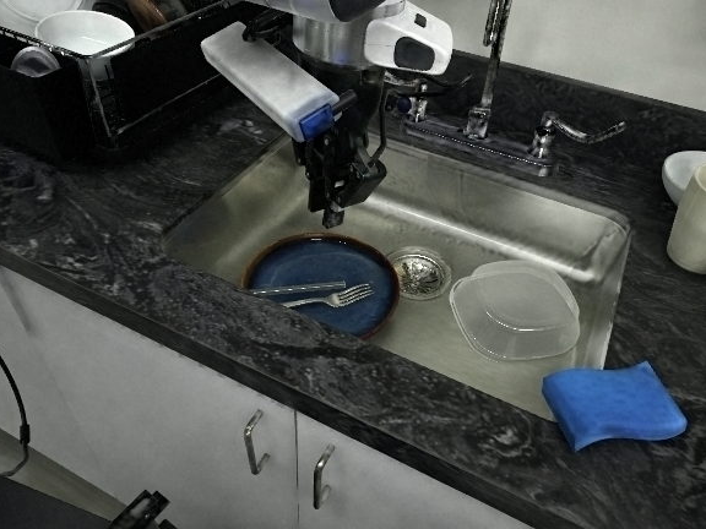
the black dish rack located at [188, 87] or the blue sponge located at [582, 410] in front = The blue sponge
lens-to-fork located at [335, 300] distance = 785 mm
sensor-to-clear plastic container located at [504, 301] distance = 760 mm
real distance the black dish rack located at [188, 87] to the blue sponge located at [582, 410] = 675 mm
